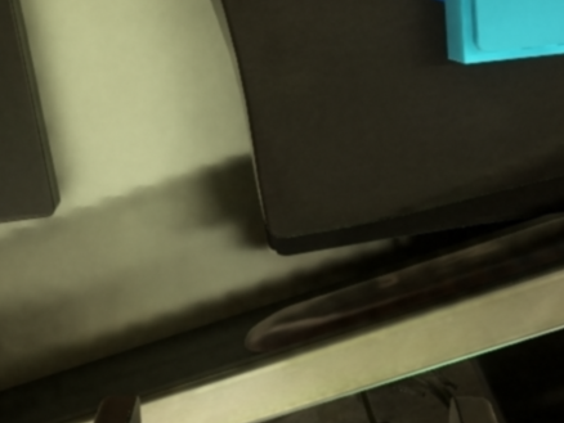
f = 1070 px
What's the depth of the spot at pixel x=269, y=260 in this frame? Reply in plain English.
Maybe 0.362 metres.
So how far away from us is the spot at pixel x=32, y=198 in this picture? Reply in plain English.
Its depth is about 0.342 metres.
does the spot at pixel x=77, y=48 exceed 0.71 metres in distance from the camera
No.
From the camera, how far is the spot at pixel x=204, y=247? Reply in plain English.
About 0.361 metres from the camera.
